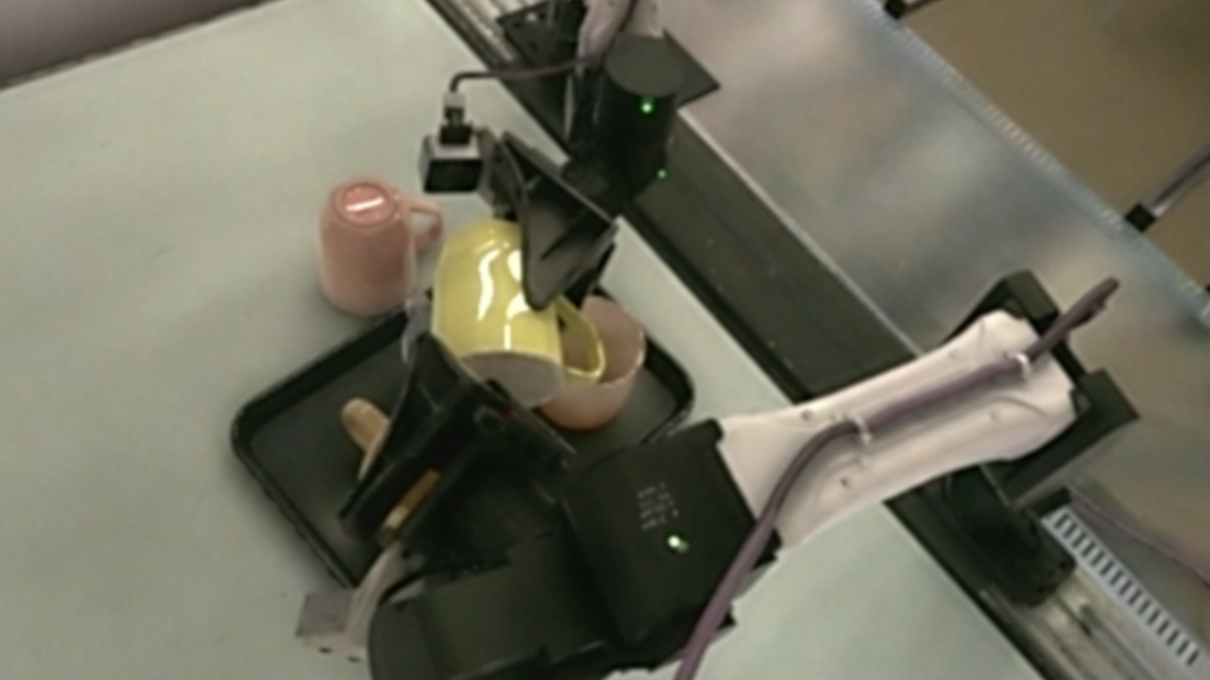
Q: What's the actual width across the pink mug at pixel (361,231)?
A: Approx. 9.2 cm.
